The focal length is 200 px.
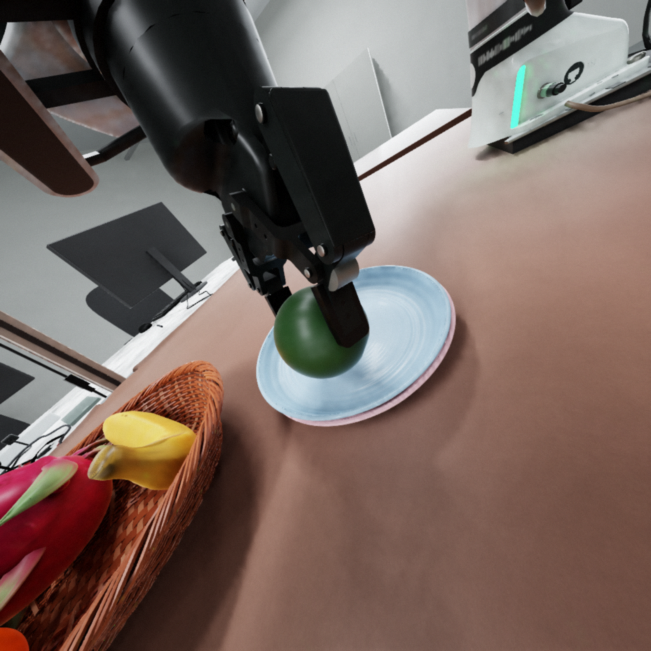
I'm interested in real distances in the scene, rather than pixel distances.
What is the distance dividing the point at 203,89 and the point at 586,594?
0.242 meters

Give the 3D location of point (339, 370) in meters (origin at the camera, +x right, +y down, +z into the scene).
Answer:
(0.009, 0.028, 0.128)

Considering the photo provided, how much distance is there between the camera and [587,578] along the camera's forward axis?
7.7cm

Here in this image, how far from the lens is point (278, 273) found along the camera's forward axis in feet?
0.581

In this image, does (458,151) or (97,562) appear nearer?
(97,562)

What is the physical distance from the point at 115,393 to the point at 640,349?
0.853 metres

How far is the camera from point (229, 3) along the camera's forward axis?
0.084 meters

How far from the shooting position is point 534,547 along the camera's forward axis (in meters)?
0.087

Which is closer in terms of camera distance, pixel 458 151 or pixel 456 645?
pixel 456 645

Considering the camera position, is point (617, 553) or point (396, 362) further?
point (396, 362)

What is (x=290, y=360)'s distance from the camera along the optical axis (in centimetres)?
12.8

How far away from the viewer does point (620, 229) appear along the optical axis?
16.9 centimetres

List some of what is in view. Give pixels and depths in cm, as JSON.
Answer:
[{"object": "yellow banana", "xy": [140, 459], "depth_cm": 12.9}]

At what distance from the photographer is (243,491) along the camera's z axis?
17.1 cm

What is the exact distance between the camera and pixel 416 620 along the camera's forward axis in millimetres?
88

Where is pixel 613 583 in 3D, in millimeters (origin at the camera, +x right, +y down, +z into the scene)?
(104, 93, 74)

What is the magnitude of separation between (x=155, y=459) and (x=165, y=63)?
0.673ft

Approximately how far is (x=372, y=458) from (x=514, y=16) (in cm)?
62.6
